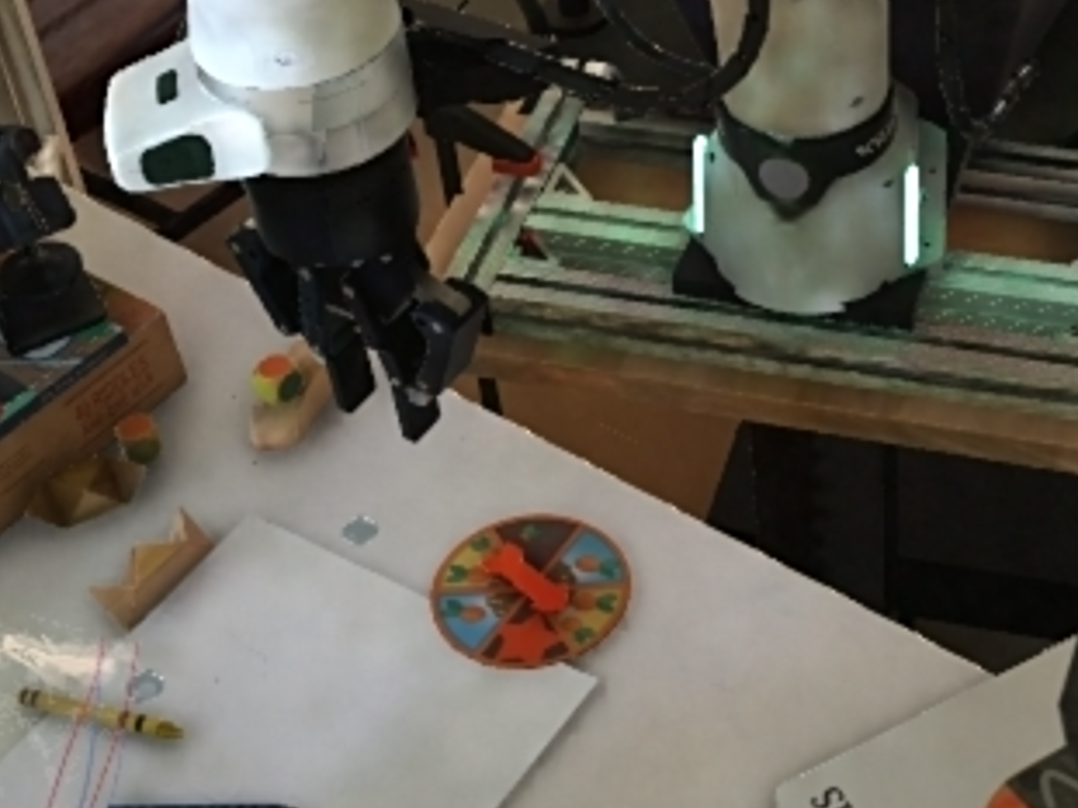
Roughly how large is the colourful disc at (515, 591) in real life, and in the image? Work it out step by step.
Real size ≈ 9.8 cm
Edges: (429, 591), (629, 591)
Size in the image = 629 - 429 = 200 px
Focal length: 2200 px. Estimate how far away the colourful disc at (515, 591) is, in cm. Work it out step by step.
Depth = focal length × real size / size in the image = 2200 × 9.8 / 200 = 107.8 cm
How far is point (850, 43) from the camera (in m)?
1.369
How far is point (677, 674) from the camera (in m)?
1.030
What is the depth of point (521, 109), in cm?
175.2
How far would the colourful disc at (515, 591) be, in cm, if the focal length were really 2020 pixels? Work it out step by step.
Depth = focal length × real size / size in the image = 2020 × 9.8 / 200 = 99.0 cm
